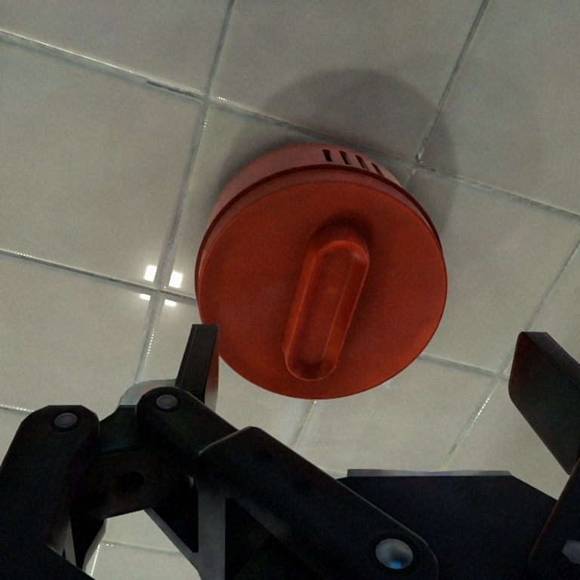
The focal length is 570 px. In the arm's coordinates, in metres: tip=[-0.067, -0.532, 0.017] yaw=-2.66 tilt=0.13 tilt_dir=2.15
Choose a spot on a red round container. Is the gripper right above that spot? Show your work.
Red round container: at (322, 231)
Going straight down, the gripper lands at: (328, 228)
Offset right in the picture ≈ -0.002 m
Offset up in the picture ≈ -0.002 m
Picture right, in the arm's axes = (cos(yaw), sin(yaw)) = (cos(-2.66), sin(-2.66)) = (-0.886, -0.463)
Picture up, in the arm's axes = (-sin(yaw), cos(yaw)) = (0.463, -0.886)
Move = offset right × picture right + offset up × picture up = -0.002 × (-0.886, -0.463) + (-0.002) × (0.463, -0.886) = (0.001, 0.003) m
Goal = tip + move = (-0.067, -0.532) + (0.001, 0.003) = (-0.066, -0.529) m
Distance to move = √(0.001² + 0.003²) = 0.003 m
Lined up (within 0.02 m)? 0.003 < 0.02, so yes
